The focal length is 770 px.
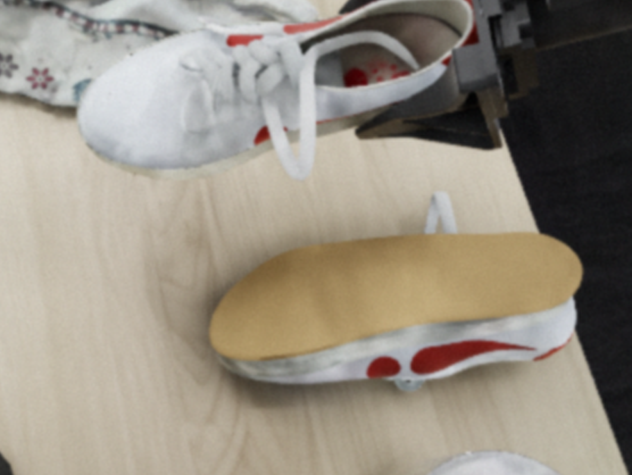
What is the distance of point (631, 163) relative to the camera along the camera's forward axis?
5.274ft

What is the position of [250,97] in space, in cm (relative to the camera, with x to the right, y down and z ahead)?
(-3.6, -7.6, 41.1)

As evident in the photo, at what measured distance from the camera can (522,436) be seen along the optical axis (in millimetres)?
535

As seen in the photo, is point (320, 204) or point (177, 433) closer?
point (177, 433)

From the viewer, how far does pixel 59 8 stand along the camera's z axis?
59.7cm

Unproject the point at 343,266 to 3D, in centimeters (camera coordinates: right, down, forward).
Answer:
(1.7, 1.9, 51.4)

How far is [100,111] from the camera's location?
16.95 inches

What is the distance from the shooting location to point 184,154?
0.431 m

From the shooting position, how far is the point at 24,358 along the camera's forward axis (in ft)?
1.697

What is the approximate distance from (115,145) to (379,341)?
201mm

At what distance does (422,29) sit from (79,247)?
0.925 ft

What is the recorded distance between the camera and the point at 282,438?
1.702 ft

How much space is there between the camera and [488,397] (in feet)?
1.776

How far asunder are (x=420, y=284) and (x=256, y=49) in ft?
0.608

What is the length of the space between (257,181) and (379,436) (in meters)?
0.202

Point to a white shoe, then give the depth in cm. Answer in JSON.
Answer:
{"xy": [388, 286], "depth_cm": 49.8}
